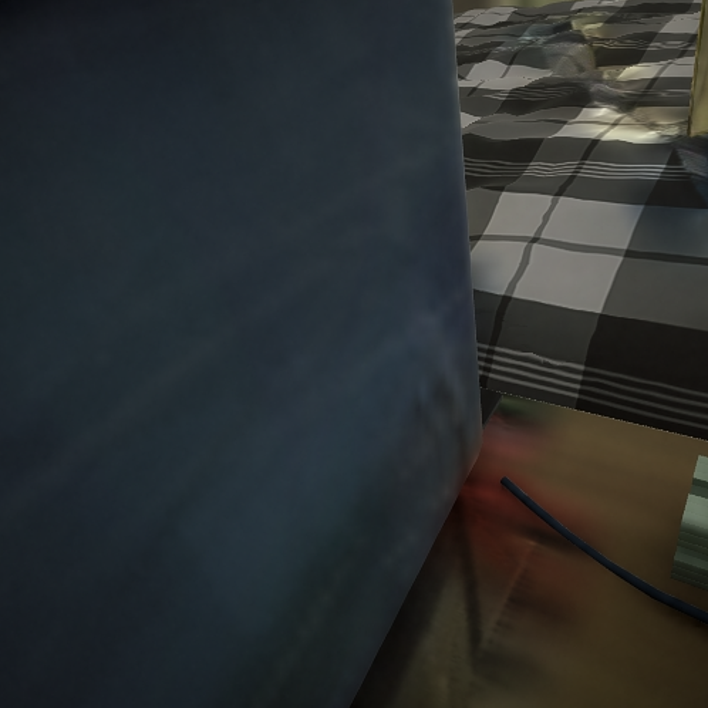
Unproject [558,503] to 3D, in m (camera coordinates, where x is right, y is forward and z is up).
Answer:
(0.097, 0.291, -0.071)

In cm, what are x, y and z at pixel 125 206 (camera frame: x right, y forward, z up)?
(-3.7, 10.0, 2.4)

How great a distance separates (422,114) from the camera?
0.182m

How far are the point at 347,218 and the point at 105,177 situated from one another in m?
0.072

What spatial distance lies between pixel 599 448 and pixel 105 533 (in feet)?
0.871

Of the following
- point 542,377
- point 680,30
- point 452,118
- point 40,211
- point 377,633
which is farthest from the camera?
point 680,30

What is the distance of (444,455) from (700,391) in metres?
0.364

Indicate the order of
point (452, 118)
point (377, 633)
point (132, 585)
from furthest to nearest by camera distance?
point (377, 633) → point (452, 118) → point (132, 585)

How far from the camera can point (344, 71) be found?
14.4 cm

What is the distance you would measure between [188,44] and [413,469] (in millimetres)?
163

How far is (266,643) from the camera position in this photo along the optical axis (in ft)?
0.530

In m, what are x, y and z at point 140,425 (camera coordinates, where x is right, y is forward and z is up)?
(-0.039, 0.111, -0.013)

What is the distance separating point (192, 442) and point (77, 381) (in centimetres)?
3.1

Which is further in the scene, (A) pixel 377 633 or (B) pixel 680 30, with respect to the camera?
(B) pixel 680 30

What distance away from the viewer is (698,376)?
1.694ft

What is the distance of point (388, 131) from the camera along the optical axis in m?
0.167

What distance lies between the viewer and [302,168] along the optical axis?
0.450 ft

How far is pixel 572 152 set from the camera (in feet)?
2.452

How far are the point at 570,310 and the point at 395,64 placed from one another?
470 mm

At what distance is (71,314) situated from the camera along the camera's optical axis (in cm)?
9.5

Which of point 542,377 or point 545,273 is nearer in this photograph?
point 542,377

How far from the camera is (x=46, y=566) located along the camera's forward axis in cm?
10.0
